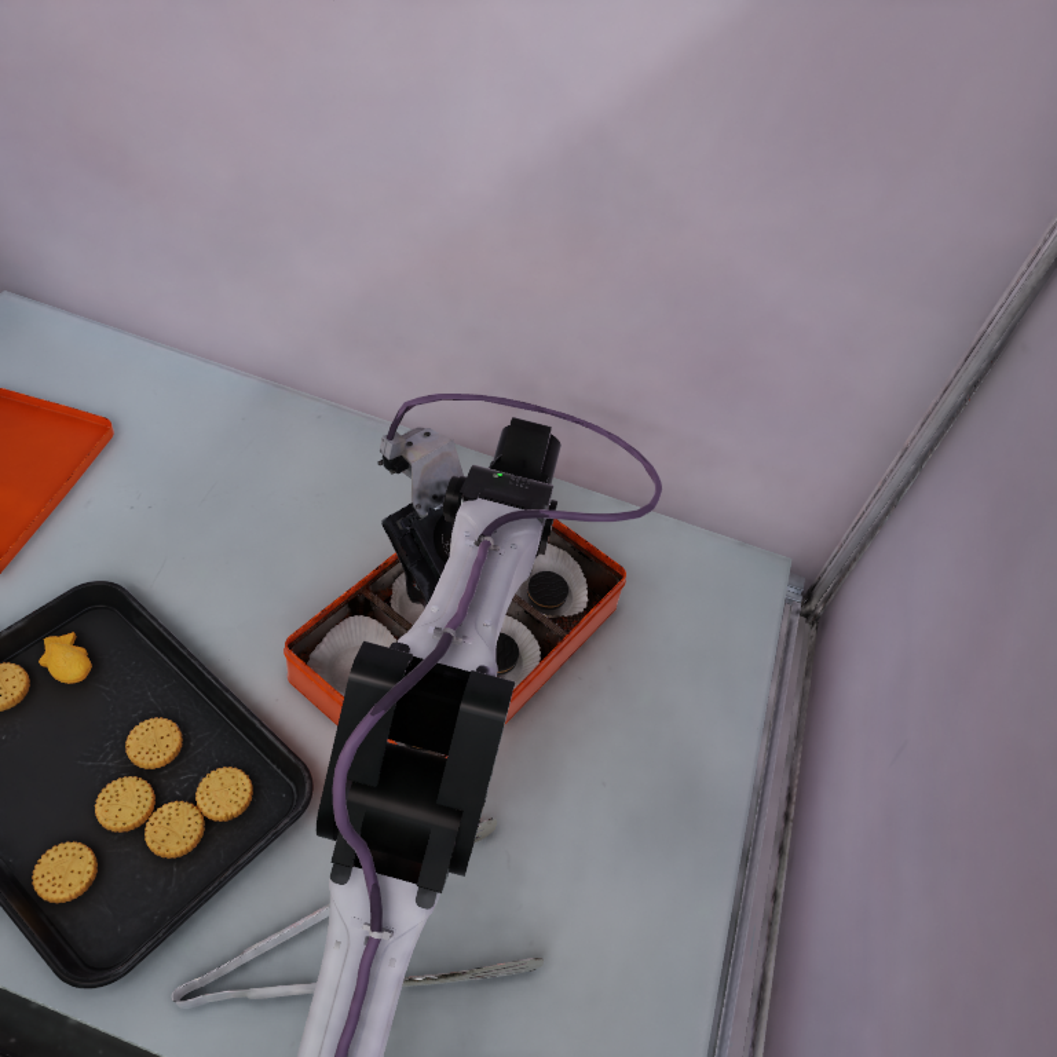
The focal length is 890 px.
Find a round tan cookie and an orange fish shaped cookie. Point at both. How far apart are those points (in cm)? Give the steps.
Round tan cookie: at (171, 833), depth ~ 76.5 cm
Orange fish shaped cookie: at (59, 664), depth ~ 84.1 cm
Offset across the image ~ 19.2 cm
Depth offset = 84.1 - 76.5 = 7.6 cm
Total distance = sqrt(offset across the image**2 + depth offset**2) = sqrt(19.2**2 + 7.6**2) = 20.6 cm
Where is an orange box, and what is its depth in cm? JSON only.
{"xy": [596, 614], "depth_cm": 93.7}
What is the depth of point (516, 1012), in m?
0.725
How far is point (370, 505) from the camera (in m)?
1.045
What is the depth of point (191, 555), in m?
0.967
